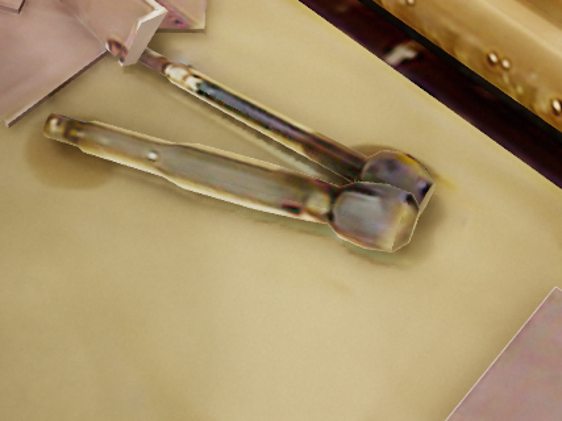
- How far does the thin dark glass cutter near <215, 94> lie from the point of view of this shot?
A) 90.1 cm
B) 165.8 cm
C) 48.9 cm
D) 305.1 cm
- C
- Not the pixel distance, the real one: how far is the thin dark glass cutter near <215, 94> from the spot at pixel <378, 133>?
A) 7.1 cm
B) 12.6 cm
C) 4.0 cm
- A
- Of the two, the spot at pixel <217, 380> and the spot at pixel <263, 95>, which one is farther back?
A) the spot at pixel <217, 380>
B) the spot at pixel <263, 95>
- B
